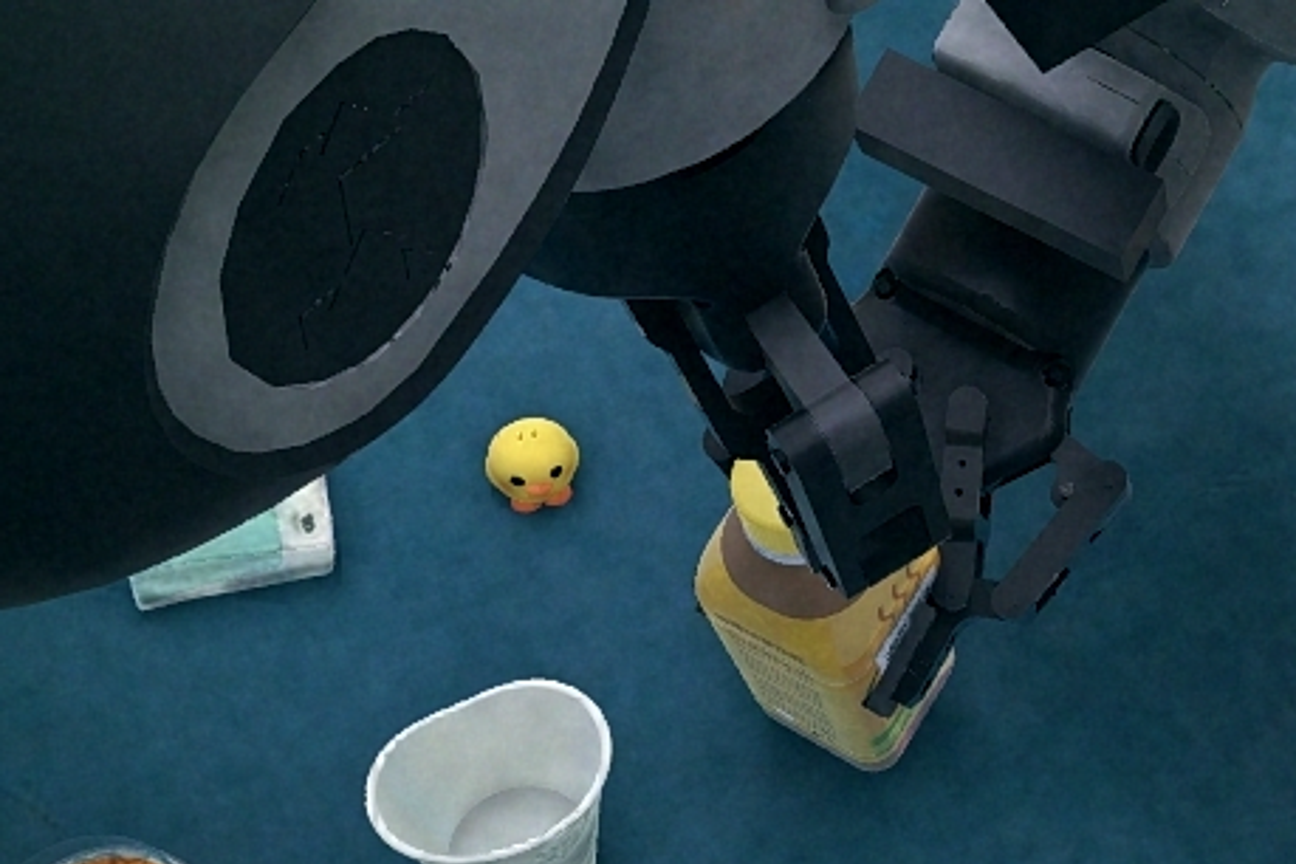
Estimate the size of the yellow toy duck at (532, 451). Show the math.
Real size ≈ 3.7 cm
Edges: (532, 417), (532, 511)
Size in pixels = 511 - 417 = 94 px
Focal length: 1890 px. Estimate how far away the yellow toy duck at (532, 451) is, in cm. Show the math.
Distance from the camera = focal length * real size / size in pixels = 1890 * 3.7 / 94 = 74.4 cm
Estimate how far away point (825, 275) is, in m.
0.354
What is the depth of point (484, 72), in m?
0.164
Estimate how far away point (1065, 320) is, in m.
0.578
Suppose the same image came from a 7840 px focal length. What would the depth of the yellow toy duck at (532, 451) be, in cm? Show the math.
Distance from the camera = focal length * real size / size in pixels = 7840 * 3.7 / 94 = 308.6 cm
